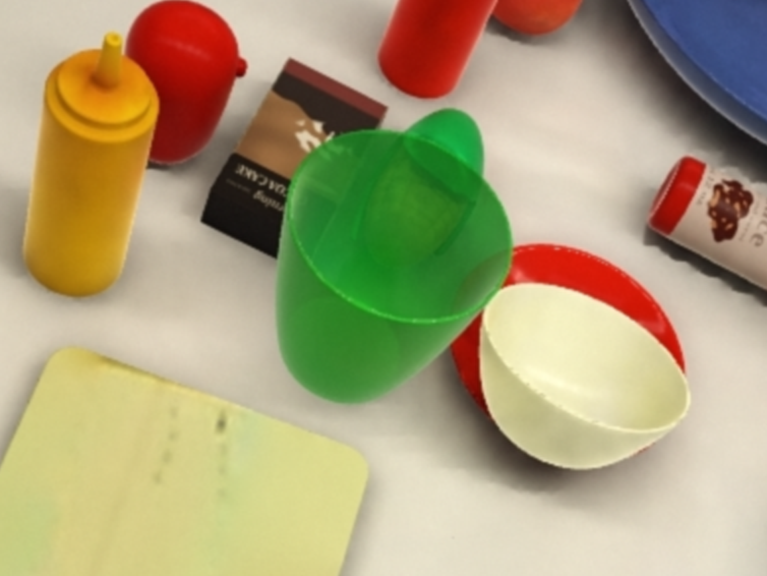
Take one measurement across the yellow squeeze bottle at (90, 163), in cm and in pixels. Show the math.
True size: about 3.4 cm
Opposite edges: (35, 156), (145, 171)
Size in pixels = sqrt((145 - 35)^2 + (171 - 156)^2) = 111 px
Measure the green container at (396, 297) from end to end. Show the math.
True size: about 9.1 cm
Opposite edges: (279, 348), (465, 162)
Size in pixels = sqrt((465 - 279)^2 + (348 - 162)^2) = 263 px
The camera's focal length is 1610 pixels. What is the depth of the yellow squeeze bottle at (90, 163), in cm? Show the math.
Distance from the camera = focal length * true size / size in pixels = 1610 * 3.4 / 111 = 49.3 cm
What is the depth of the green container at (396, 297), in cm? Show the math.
Distance from the camera = focal length * true size / size in pixels = 1610 * 9.1 / 263 = 55.7 cm
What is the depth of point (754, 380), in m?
0.65
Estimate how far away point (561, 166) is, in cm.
66.9
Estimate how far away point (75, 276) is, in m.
0.55
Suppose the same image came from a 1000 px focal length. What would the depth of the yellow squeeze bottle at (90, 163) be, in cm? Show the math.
Distance from the camera = focal length * true size / size in pixels = 1000 * 3.4 / 111 = 30.6 cm
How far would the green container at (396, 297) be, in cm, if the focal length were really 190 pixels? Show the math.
Distance from the camera = focal length * true size / size in pixels = 190 * 9.1 / 263 = 6.6 cm
